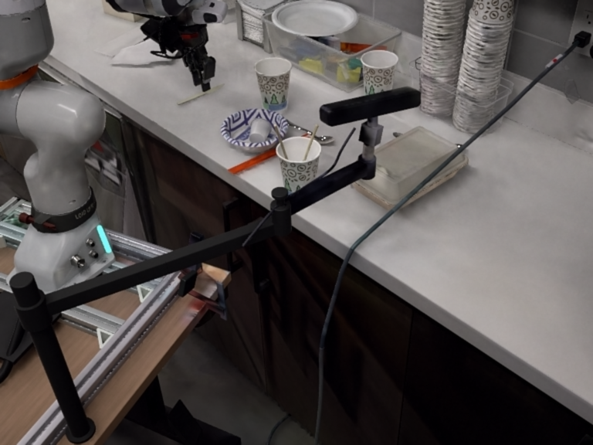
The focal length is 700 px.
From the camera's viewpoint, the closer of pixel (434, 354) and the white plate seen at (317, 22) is pixel (434, 354).
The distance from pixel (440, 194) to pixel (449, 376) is 1.2 feet.
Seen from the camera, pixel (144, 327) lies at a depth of 4.3 feet.
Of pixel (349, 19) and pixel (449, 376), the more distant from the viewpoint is pixel (349, 19).
